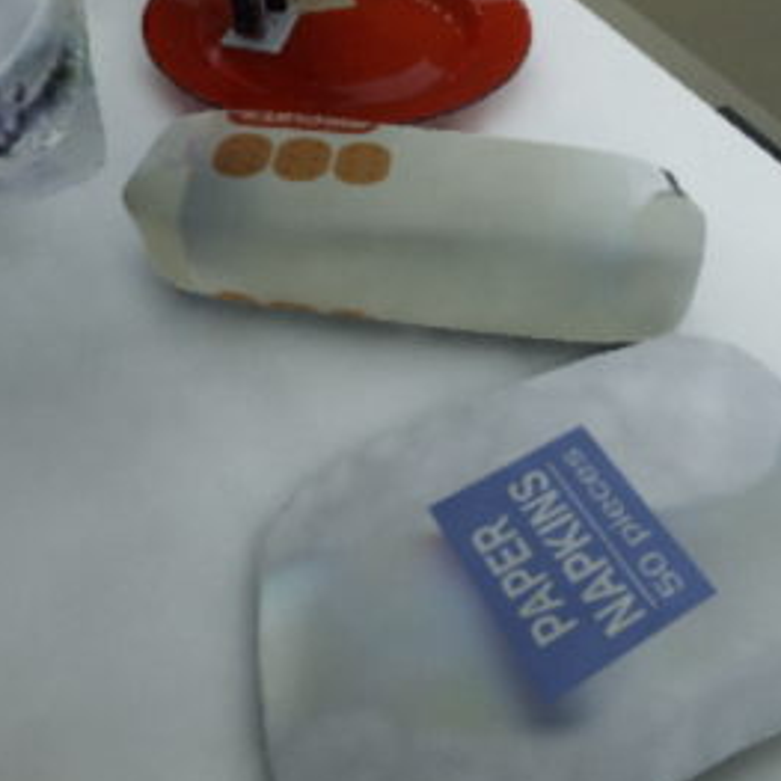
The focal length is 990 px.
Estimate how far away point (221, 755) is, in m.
0.35
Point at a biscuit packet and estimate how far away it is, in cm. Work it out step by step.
Pixel: (405, 233)
Edges: (122, 191), (703, 259)
Span in pixels = √((703 - 122)² + (259 - 191)²) = 585 px
True span ≈ 27.1 cm
Distance from the camera = focal length · true span / span in pixels = 990 · 27.1 / 585 = 45.9 cm
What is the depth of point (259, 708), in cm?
36.1
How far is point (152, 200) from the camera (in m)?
0.46
